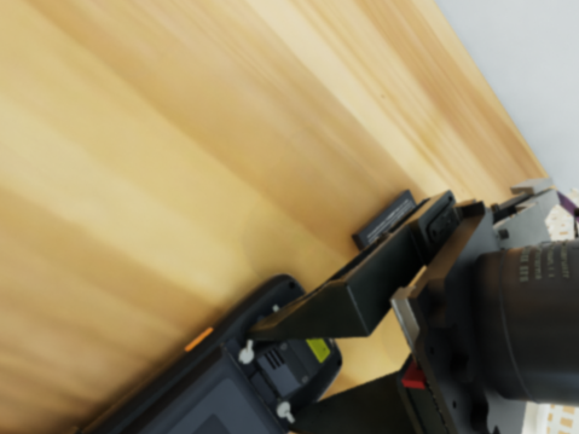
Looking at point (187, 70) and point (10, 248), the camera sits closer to point (10, 248).
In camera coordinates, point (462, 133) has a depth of 34.4 centimeters.
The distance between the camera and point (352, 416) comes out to 15.6 centimeters.
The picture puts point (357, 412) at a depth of 15.7 centimeters.
